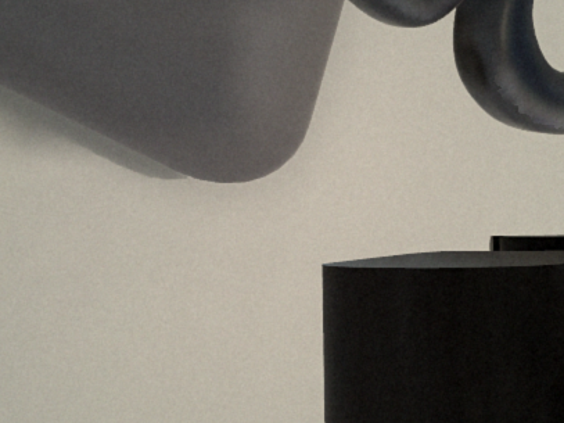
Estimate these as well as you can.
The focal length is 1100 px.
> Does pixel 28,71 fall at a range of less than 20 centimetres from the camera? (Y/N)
N.
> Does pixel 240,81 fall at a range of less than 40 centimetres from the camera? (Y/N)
Y.
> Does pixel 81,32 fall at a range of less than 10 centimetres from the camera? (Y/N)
N.
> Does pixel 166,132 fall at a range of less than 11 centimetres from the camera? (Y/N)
N.
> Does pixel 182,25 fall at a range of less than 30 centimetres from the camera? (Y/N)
Y.
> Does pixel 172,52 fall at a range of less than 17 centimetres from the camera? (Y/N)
N.
